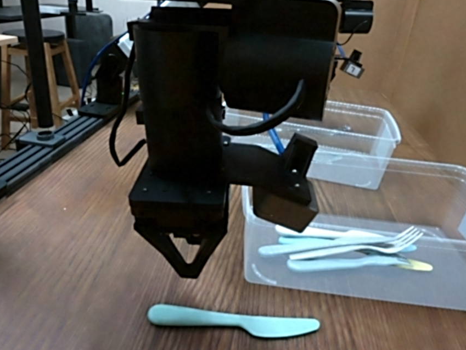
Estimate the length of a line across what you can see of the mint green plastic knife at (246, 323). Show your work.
True size ~ 16.4 cm
Endpoints: (148, 314), (312, 330)
Apparent size = sqrt((312 - 148)**2 + (330 - 314)**2) = 165 px
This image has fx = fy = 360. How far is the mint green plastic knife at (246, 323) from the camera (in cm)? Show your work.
Distance = focal length * true size / apparent size = 360 * 16.4 / 165 = 35.8 cm
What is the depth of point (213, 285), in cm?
40.4
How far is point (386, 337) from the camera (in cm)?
35.9
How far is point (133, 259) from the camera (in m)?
0.432
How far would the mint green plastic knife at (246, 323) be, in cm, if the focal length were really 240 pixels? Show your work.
Distance = focal length * true size / apparent size = 240 * 16.4 / 165 = 23.9 cm
